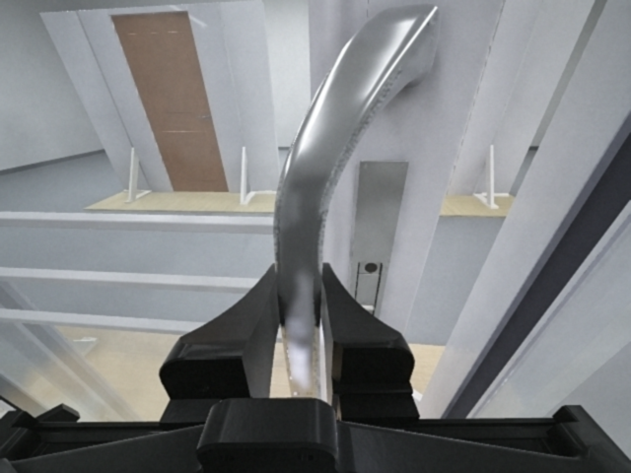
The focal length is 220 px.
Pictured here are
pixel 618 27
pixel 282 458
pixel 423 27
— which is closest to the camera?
pixel 282 458

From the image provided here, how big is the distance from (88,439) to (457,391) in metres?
0.368

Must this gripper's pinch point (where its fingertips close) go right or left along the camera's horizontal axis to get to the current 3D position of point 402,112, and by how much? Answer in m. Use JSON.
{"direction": "right", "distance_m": 0.052}

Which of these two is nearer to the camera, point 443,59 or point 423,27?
point 423,27

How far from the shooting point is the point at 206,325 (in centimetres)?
7.5

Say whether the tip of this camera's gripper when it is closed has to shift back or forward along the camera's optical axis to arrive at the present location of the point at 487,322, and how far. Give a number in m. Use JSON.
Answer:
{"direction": "forward", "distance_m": 0.103}

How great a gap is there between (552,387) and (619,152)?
209 millimetres

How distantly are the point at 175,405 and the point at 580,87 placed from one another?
284mm

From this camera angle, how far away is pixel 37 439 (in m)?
0.063

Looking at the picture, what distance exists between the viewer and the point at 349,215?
0.478ft

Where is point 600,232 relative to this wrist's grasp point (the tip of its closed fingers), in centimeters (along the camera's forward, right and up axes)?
(1.0, 19.2, 2.6)

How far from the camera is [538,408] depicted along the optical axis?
0.755ft

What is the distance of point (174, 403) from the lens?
6.7 cm

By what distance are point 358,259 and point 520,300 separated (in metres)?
0.167

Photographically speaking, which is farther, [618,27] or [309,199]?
[618,27]

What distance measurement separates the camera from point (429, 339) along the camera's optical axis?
1220 millimetres

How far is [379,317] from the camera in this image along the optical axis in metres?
0.189

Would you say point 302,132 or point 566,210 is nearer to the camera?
point 302,132

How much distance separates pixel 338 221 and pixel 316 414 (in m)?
0.123

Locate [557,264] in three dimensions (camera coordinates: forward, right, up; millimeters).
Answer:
(172, 185, -22)

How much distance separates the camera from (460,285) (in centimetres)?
156.6

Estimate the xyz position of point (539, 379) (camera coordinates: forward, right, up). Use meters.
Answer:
(0.205, 0.204, -0.131)

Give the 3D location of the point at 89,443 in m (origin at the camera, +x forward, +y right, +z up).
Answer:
(0.064, -0.064, -0.059)

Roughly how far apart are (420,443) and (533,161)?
24.1 cm

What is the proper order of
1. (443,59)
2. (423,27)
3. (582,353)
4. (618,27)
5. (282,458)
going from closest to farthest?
1. (282,458)
2. (423,27)
3. (443,59)
4. (618,27)
5. (582,353)

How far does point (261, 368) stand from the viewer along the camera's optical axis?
8.2 cm

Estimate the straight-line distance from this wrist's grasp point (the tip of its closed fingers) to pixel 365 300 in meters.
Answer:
0.072
